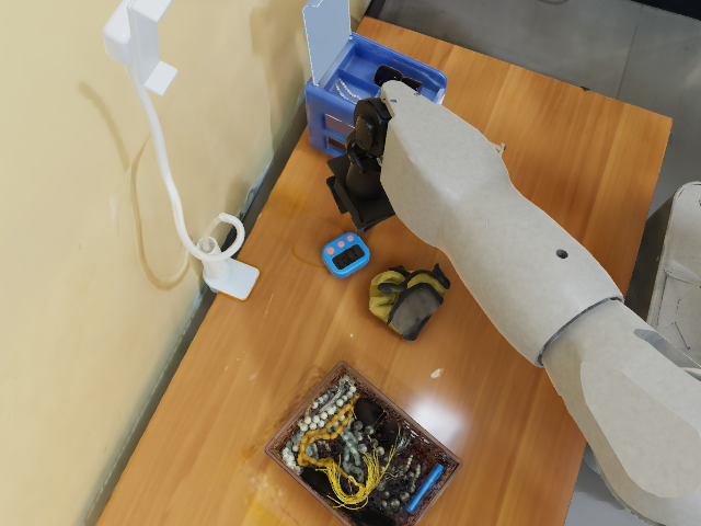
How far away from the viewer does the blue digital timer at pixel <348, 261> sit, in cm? 98 cm
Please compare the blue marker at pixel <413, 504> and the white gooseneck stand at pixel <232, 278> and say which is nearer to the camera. the blue marker
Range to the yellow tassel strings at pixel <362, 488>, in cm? 82 cm
